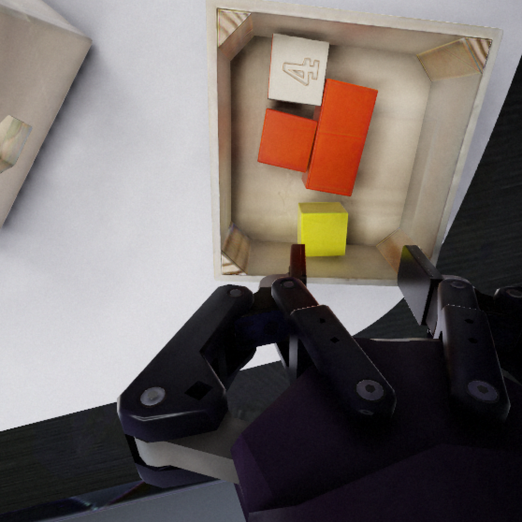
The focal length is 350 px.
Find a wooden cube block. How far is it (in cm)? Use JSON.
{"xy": [303, 79], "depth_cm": 18.1}
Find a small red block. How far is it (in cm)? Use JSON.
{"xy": [295, 140], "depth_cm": 19.5}
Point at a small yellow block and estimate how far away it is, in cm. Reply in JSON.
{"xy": [326, 227], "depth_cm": 22.0}
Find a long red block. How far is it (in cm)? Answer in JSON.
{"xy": [332, 166], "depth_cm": 20.3}
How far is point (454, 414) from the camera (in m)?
0.079
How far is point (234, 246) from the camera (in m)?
0.212
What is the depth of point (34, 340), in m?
0.277
